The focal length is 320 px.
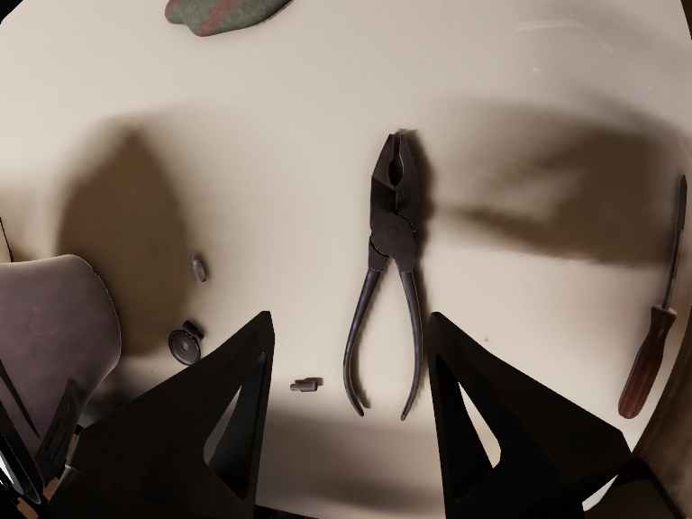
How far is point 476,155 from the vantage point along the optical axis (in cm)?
16.5

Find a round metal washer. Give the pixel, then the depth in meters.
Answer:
[195,352], 0.218 meters

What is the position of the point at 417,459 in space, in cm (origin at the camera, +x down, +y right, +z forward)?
(15.5, 5.6, 21.2)

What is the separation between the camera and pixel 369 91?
167 millimetres

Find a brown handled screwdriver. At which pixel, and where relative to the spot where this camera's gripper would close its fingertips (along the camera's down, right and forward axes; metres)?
(643, 362), offset (0.053, 0.218, 0.045)

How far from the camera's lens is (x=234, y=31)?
16.8 cm

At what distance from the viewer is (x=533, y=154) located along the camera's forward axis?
0.16 m

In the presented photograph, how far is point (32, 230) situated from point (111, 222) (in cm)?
15.6

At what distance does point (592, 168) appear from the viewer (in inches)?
6.06

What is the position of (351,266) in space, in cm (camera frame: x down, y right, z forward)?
(0.4, 0.3, 18.9)

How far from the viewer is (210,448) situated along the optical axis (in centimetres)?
24.2

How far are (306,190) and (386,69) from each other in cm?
8.6

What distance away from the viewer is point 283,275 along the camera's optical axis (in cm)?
19.6

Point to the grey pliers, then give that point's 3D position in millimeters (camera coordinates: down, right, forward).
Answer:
(398, 223), at (-19, 28, 168)

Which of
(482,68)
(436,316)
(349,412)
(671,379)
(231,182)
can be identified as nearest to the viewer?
(436,316)

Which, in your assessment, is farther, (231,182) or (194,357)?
(194,357)

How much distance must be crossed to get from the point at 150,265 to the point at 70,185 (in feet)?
0.41

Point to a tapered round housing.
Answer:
(72, 302)

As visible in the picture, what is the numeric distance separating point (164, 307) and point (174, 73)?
0.17m

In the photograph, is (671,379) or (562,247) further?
(671,379)

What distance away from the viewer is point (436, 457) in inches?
8.24
